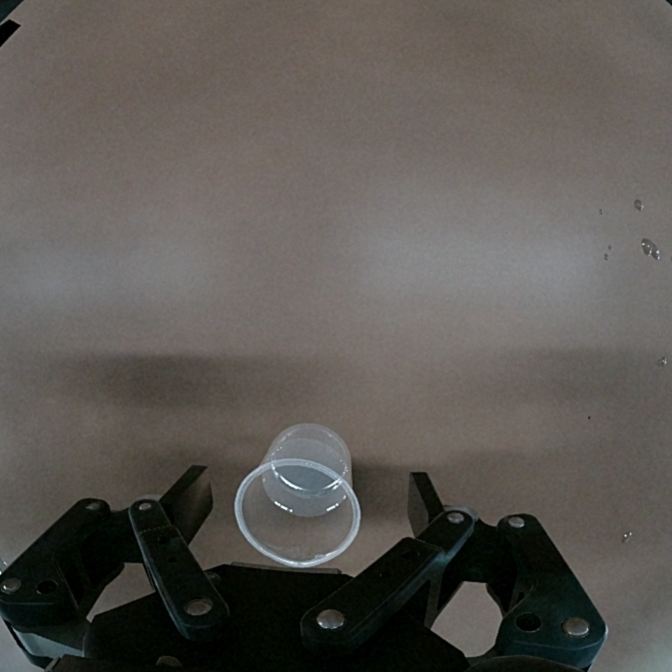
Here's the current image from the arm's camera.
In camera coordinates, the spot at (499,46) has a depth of 17.3 cm.
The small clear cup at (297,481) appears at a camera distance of 16.4 cm.
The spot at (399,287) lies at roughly 18.3 cm from the camera.
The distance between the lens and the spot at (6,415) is 19.3 cm.
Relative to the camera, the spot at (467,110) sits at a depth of 17.7 cm.
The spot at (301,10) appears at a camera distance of 17.5 cm.
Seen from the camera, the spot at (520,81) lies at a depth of 17.4 cm.
